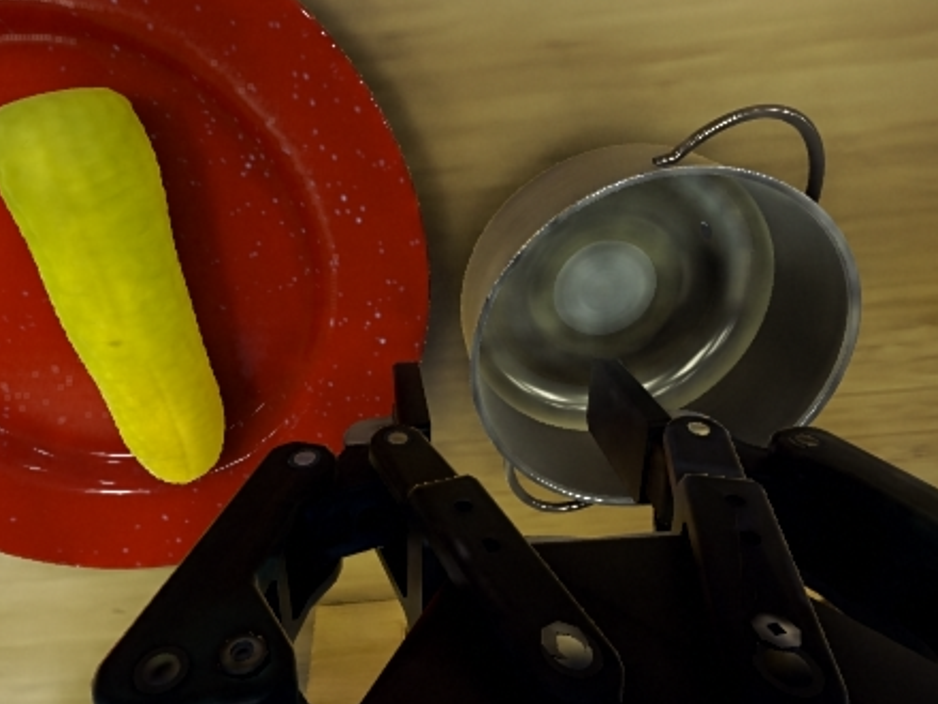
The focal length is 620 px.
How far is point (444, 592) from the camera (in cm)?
9.0
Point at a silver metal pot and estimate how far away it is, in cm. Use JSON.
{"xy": [670, 282], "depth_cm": 24.1}
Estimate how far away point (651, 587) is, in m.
0.09
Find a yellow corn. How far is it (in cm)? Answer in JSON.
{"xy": [84, 167], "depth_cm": 17.6}
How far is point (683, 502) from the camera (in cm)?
10.3
